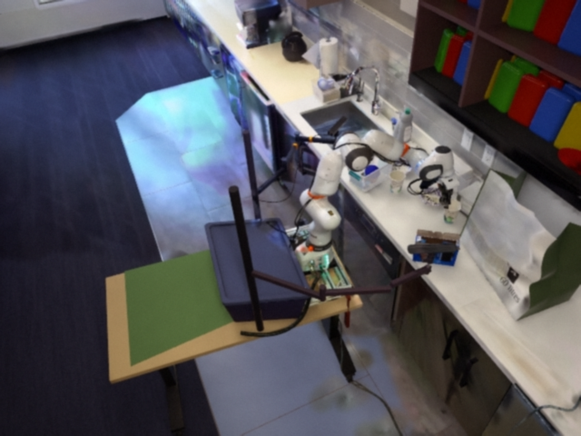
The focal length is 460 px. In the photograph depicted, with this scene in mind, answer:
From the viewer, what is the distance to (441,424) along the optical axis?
2532 millimetres

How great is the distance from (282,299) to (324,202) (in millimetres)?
479

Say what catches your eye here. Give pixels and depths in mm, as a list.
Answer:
- paper roll (329, 62): 3413 mm
- paper cup (450, 212): 2348 mm
- tub (287, 311): 2127 mm
- grey bottle (405, 124): 2862 mm
- cord (261, 334): 2119 mm

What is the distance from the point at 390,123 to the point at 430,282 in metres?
1.35

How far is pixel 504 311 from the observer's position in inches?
79.88

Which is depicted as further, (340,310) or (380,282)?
(380,282)

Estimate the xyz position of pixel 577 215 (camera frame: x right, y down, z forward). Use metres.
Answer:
(1.169, -0.009, 1.876)

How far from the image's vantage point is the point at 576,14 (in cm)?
151.5

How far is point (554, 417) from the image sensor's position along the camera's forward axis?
5.561 feet

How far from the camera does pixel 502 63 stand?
192.9 centimetres

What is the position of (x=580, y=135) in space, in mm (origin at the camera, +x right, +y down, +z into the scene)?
(1037, -294, 1649)

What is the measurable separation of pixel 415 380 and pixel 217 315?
129.2cm

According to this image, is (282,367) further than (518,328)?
Yes

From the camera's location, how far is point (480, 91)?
198.8 cm

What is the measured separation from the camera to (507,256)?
79.17 inches

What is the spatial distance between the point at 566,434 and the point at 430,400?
3.392ft

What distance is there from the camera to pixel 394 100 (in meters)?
3.05

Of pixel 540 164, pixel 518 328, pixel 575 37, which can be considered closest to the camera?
pixel 575 37
